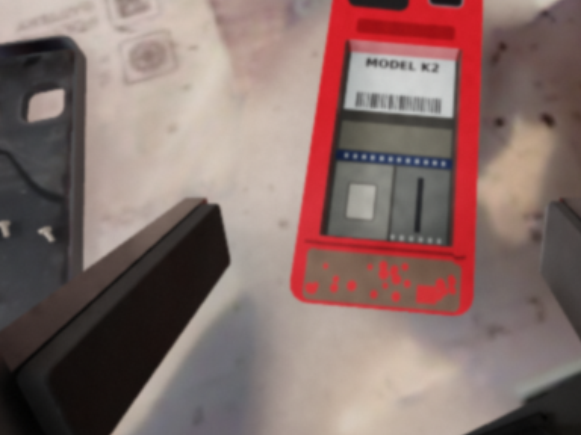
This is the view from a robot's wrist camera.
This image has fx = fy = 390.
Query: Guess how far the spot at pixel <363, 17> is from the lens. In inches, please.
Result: From where the picture was taken, the spot at pixel <363, 17> is about 5 inches away.
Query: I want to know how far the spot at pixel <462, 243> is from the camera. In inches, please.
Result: Along the camera's viewing axis, the spot at pixel <462, 243> is 4 inches out.
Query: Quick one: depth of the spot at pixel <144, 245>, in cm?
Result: Seen from the camera, the spot at pixel <144, 245> lies at a depth of 7 centimeters.
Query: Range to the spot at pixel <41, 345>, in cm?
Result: In camera coordinates, the spot at pixel <41, 345> has a depth of 5 centimeters.
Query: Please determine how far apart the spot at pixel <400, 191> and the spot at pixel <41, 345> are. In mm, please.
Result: Taking depth into account, the spot at pixel <400, 191> and the spot at pixel <41, 345> are 82 millimeters apart.
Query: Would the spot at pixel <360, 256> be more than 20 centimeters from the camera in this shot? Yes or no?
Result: no
